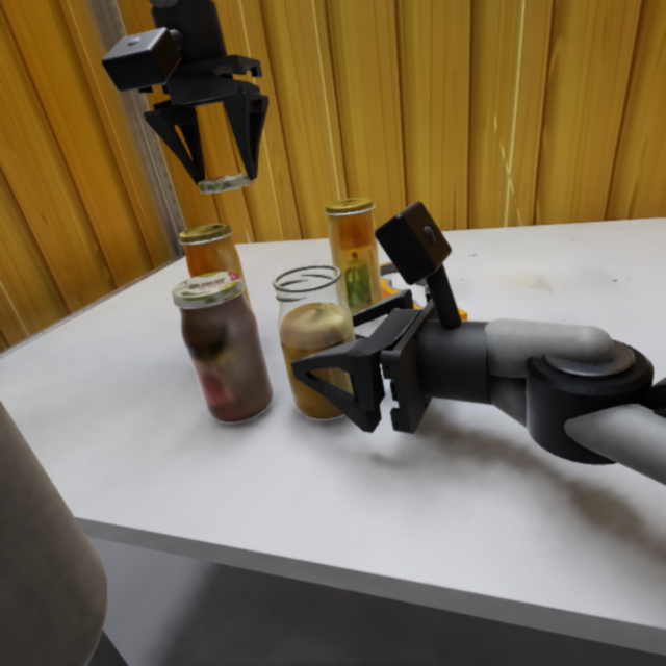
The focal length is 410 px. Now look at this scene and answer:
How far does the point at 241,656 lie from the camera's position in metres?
0.857

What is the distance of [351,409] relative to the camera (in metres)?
0.293

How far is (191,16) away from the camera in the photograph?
34.0 cm

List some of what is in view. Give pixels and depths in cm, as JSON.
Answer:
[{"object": "small jar", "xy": [209, 340], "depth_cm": 32.0}]

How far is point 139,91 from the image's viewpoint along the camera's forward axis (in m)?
0.368

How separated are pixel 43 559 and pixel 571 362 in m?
0.224

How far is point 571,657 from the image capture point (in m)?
0.781

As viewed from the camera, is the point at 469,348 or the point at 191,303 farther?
the point at 191,303

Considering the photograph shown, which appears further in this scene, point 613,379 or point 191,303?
point 191,303

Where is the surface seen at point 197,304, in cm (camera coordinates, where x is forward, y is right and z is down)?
(30.9, -10.3, -2.2)

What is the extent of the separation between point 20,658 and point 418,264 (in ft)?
0.745

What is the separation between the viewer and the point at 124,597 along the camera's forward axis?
1004mm

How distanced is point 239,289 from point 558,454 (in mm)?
245

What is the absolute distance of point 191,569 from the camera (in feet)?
3.433

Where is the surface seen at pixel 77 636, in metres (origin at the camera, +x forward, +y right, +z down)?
(0.083, -0.052, 0.062)

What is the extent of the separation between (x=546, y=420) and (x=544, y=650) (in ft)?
2.847

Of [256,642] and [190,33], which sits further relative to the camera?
[256,642]

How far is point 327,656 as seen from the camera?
0.837 m
